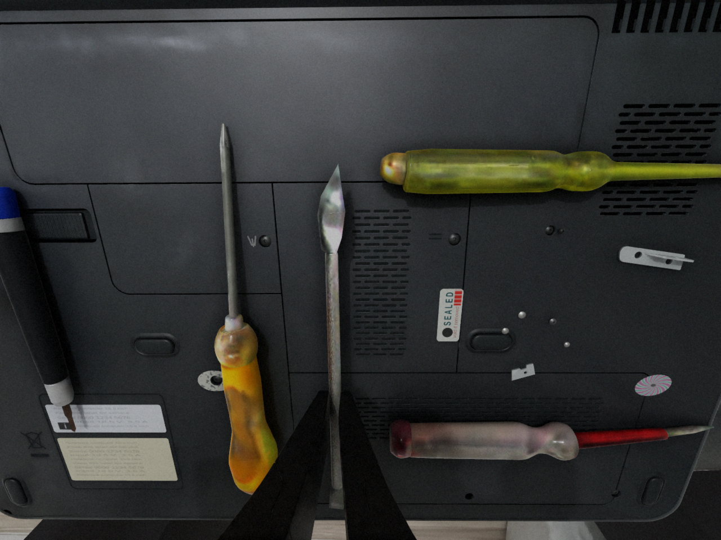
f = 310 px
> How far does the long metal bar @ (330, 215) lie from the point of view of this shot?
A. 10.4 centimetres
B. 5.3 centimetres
A
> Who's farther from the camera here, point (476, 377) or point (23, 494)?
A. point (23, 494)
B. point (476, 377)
A
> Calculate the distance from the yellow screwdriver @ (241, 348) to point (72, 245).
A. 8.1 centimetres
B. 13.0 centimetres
A
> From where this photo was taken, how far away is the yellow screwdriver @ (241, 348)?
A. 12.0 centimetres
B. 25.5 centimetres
A
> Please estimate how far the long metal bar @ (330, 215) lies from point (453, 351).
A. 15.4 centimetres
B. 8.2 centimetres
B
